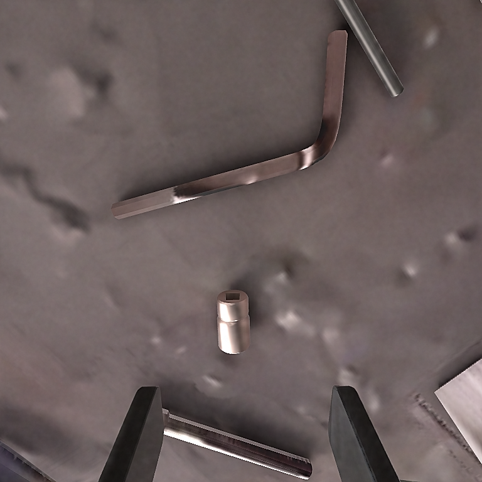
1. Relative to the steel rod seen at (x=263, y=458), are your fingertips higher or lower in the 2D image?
In the 2D image, the fingertips appear higher than the steel rod seen at (x=263, y=458).
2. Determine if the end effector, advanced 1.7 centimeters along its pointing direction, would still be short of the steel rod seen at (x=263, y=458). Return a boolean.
True
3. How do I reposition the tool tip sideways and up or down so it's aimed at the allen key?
Adjust 3.2 centimeters to the right and 10.4 centimeters up.
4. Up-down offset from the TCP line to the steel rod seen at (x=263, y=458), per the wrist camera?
7.8 centimeters down.
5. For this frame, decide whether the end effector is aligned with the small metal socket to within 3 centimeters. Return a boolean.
True
